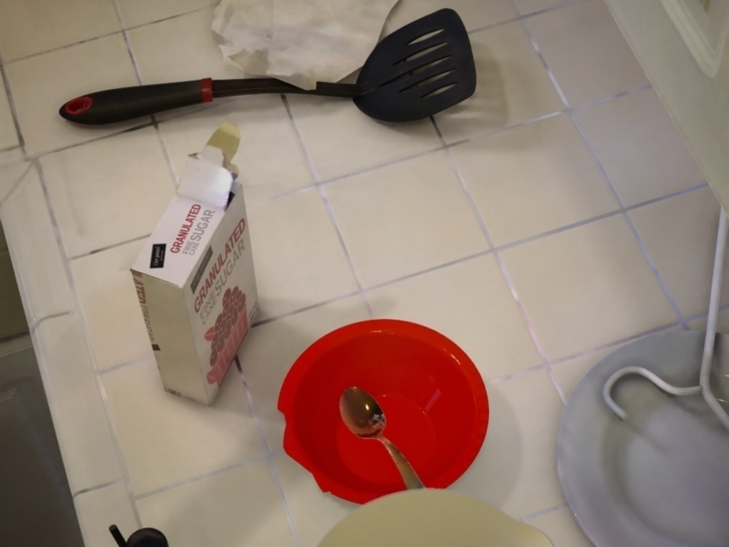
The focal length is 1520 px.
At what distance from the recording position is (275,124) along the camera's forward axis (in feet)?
4.22

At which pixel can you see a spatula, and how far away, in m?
(379, 68), 1.298 m

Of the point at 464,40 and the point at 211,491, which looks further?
the point at 464,40

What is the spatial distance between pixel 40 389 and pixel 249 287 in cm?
44.7

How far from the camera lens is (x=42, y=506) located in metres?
1.70

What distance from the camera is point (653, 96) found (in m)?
1.29

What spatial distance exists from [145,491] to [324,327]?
187 millimetres

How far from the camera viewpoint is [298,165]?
4.145 ft

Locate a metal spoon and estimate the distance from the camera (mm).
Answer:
(354, 409), 1121 mm

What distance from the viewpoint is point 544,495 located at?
1.09 m

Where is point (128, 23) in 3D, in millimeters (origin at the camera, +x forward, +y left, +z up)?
(1357, 211, 224)

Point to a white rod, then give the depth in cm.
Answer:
(714, 290), 114.8 cm

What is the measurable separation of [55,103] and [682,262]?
1.793 feet

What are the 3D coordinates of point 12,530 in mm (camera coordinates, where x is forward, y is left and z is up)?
(1717, 398, -291)

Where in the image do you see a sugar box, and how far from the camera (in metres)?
(211,252), 1.039 metres

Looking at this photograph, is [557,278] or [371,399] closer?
[371,399]

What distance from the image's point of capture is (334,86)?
129.1 cm

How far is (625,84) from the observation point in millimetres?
1297

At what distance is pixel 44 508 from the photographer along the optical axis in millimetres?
1704

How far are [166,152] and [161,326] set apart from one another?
0.26 m

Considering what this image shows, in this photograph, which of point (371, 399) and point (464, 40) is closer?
point (371, 399)
